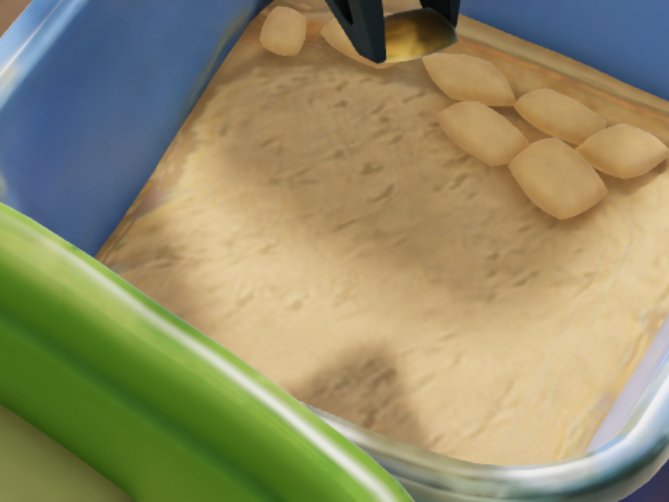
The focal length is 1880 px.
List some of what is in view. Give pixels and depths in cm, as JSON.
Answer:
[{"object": "small pillow-shaped food", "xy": [409, 45], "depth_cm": 63.0}, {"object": "beige dough chunk", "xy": [556, 110], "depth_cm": 76.1}]

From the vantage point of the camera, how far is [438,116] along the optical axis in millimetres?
764

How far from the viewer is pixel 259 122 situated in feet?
2.57

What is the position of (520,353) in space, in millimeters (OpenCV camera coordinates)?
(69, 38, 704)

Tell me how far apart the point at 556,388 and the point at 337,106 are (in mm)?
164

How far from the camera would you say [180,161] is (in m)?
0.78

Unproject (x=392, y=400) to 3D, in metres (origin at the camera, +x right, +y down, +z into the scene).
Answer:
(0.021, 0.055, 0.697)

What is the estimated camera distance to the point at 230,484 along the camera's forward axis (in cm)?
58.9

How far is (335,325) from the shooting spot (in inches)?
28.16

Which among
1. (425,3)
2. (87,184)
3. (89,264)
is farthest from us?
(87,184)

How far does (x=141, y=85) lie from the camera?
754 mm

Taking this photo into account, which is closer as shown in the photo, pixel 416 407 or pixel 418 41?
pixel 418 41

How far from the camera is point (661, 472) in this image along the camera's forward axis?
714 mm

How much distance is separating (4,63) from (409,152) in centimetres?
17.2

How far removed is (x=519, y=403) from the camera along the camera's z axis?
0.69 metres

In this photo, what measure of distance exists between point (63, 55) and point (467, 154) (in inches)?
6.63

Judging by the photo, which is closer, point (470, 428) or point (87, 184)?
point (470, 428)

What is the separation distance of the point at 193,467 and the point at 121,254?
17.1cm
